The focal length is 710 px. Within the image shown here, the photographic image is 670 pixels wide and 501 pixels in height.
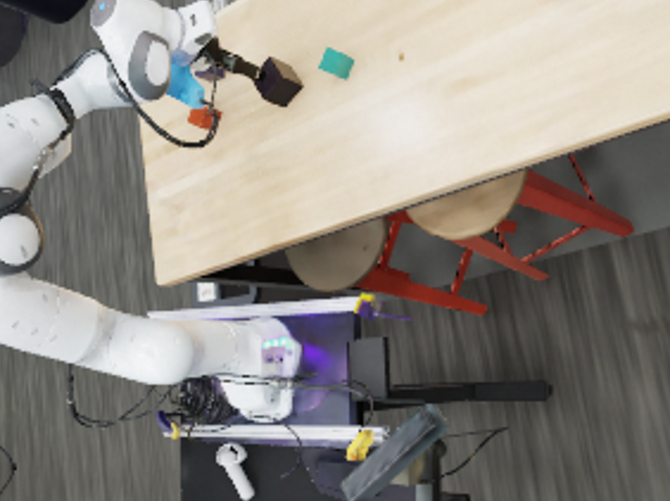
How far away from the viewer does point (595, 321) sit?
6.829 feet

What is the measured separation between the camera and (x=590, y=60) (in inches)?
45.38

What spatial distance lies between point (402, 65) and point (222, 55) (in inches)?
13.45

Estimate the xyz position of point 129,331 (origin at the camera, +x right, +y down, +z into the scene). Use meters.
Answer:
(-0.346, 0.138, 1.197)

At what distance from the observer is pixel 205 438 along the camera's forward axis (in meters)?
1.603

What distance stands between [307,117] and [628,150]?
3.550 ft

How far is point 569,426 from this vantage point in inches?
82.43

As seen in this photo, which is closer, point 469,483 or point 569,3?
point 569,3

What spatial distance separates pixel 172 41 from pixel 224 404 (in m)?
0.752

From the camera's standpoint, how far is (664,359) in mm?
1952

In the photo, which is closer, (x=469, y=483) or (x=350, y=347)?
(x=350, y=347)

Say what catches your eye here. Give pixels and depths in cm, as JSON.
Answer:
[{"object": "black cube", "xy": [283, 79], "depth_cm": 148.5}, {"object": "stool", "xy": [526, 188], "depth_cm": 156.2}]

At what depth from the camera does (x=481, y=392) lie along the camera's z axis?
217.9 cm

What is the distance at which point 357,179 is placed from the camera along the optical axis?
4.660 feet

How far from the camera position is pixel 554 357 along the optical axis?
7.035 ft

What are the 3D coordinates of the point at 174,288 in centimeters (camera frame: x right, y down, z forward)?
(-73.2, 17.8, 325.3)

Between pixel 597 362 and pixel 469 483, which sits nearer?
pixel 597 362

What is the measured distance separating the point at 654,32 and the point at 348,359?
78.2 centimetres
